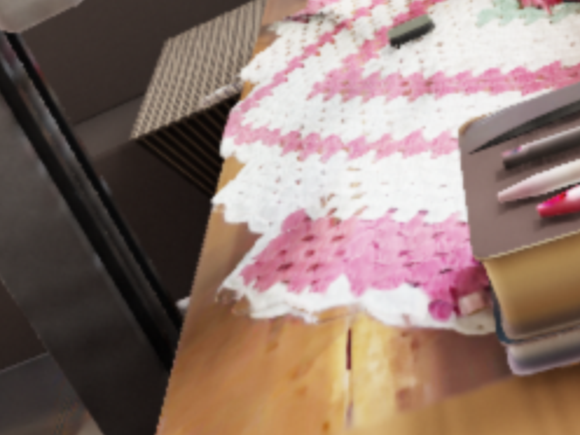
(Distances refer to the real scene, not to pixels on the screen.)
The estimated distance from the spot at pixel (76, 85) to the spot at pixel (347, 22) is 1604 millimeters.
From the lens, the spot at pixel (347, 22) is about 1071 millimeters away.
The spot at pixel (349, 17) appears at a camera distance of 1085 millimeters.
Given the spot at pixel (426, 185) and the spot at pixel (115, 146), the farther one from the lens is the spot at pixel (115, 146).
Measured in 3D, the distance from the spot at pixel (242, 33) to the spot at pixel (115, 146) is 525 millimeters.
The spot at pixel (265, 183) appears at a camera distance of 787 millimeters.
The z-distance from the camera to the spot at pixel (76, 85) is 2546 millimeters.
